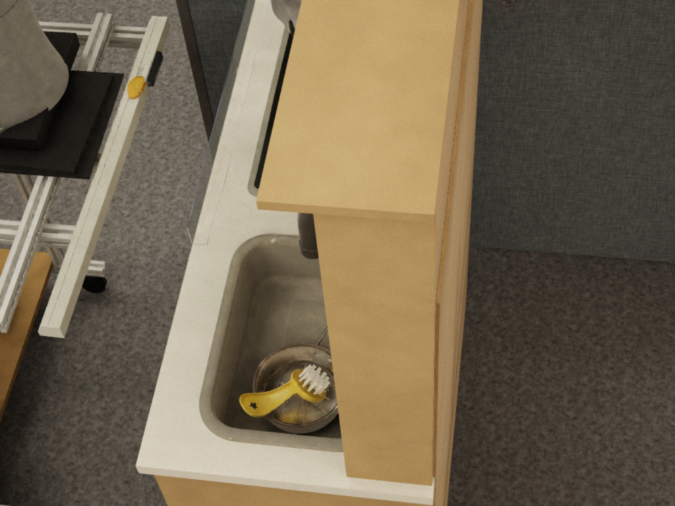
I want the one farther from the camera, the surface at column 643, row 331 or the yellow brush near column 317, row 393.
the surface at column 643, row 331
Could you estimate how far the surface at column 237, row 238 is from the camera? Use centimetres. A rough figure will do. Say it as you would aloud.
one hundred twenty-six centimetres
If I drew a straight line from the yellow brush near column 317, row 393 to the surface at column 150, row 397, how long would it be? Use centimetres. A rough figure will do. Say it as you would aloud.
seventy-five centimetres
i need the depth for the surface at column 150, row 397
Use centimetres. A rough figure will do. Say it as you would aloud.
one hundred eighty-eight centimetres
